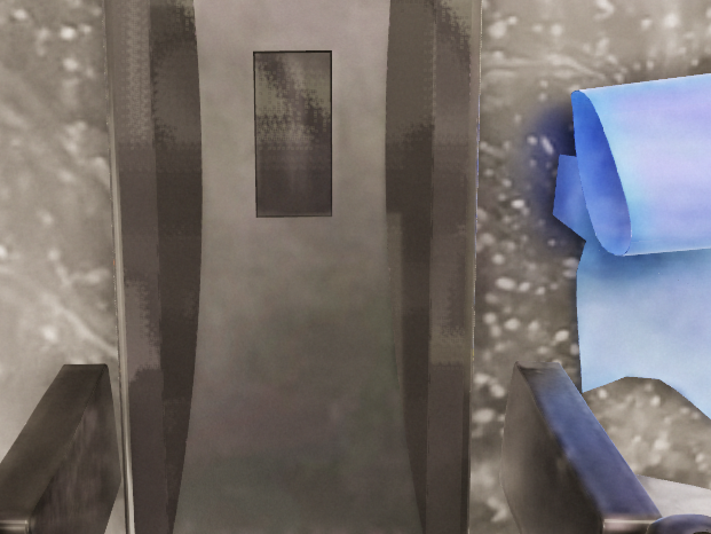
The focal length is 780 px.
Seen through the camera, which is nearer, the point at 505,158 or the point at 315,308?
the point at 315,308

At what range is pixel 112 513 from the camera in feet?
0.432

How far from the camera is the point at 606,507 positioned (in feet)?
0.274

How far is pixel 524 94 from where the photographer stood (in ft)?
0.430

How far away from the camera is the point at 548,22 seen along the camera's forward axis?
0.130 metres

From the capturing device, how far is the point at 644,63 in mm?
132

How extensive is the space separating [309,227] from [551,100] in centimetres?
5.2

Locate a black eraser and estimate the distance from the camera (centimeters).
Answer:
(303, 301), 10.3 centimeters

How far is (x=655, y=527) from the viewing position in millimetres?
76

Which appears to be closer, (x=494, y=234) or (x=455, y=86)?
(x=455, y=86)

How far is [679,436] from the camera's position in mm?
139

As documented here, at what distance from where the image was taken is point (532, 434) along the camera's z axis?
0.104m

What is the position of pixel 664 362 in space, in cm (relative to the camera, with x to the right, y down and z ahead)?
(5.2, 1.6, 13.6)

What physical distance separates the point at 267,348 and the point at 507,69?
0.204ft

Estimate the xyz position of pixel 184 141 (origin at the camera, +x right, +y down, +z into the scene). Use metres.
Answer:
(-0.022, -0.016, 0.100)

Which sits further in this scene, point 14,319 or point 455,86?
point 14,319

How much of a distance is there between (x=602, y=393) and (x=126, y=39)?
9.6 centimetres

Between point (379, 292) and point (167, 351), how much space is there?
0.096 feet
